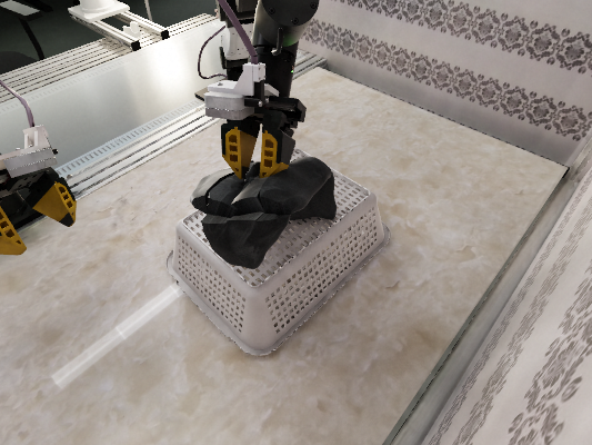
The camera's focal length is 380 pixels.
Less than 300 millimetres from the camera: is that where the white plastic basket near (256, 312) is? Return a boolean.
false

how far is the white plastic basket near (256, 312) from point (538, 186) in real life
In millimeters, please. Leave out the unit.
646

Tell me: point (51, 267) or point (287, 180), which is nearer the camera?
point (287, 180)

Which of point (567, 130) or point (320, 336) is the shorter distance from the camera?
point (320, 336)

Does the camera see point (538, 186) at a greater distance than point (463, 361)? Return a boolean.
true

